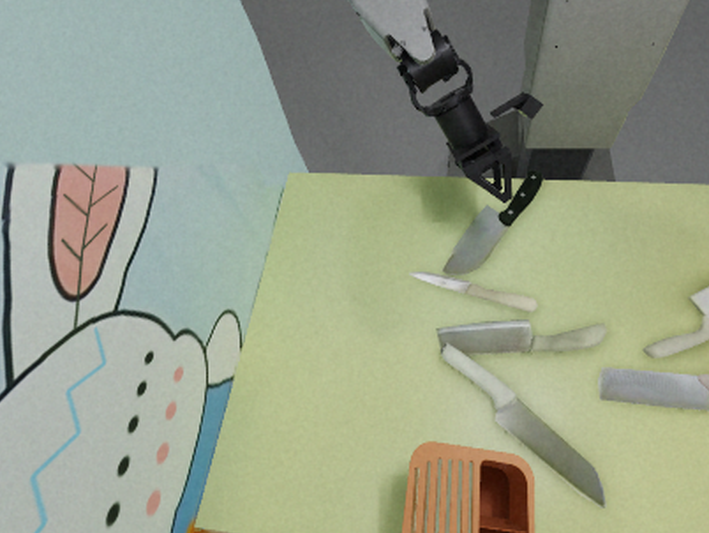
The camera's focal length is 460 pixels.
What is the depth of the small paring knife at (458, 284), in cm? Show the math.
True span ≈ 22.6 cm
Endpoints: (411, 272), (537, 306)
Span in the image = √((537 − 411)² + (306 − 272)²) = 131 px
Depth = focal length × true span ÷ span in the image = 460 × 22.6 ÷ 131 = 79.4 cm
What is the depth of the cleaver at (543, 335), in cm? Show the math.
True span ≈ 26.6 cm
Endpoints: (437, 339), (604, 334)
Span in the image = √((604 − 437)² + (339 − 334)²) = 167 px
Depth = focal length × true span ÷ span in the image = 460 × 26.6 ÷ 167 = 73.3 cm
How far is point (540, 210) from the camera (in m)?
0.869
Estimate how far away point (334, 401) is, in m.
0.736
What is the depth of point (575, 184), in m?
0.889
